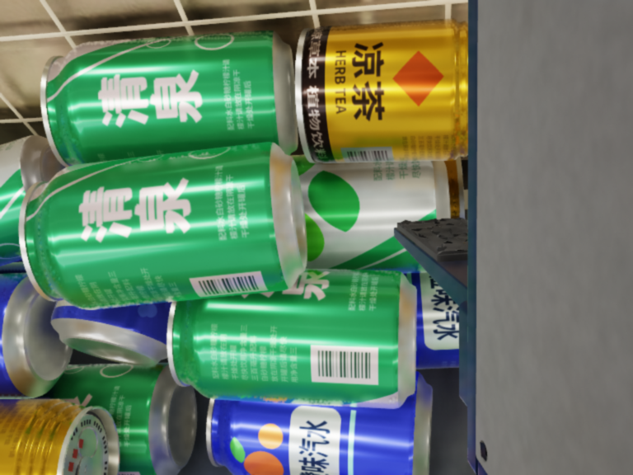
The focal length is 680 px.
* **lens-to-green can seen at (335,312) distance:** 30.5 centimetres
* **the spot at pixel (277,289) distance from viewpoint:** 29.3 centimetres
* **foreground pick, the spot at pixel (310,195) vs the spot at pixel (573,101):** The spot at pixel (573,101)
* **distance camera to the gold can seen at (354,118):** 30.4 centimetres
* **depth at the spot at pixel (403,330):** 30.1 centimetres
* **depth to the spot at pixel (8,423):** 31.0 centimetres
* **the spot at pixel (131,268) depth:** 27.9 centimetres
